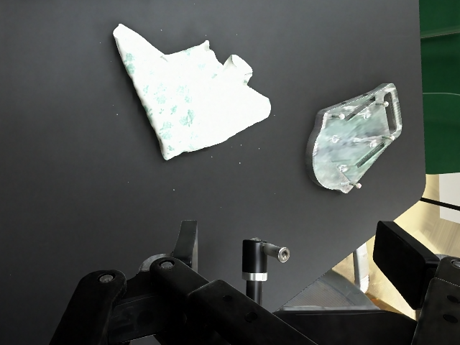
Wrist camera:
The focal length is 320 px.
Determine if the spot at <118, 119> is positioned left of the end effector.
Yes.
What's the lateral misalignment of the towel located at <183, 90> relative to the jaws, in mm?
79 millimetres to the left or so.
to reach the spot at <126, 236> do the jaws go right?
No.
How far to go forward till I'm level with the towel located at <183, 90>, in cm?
Roughly 29.2 centimetres.
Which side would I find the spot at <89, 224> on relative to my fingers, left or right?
Going by the photo, left.
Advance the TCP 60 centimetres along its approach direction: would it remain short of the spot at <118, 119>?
No.
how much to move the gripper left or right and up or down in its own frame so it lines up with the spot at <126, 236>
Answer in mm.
Aligning the claw with the spot at <126, 236> in the gripper's own frame takes 169 millimetres to the left and 145 millimetres down.
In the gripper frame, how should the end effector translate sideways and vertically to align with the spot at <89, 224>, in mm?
Move 211 millimetres to the left and 116 millimetres down.
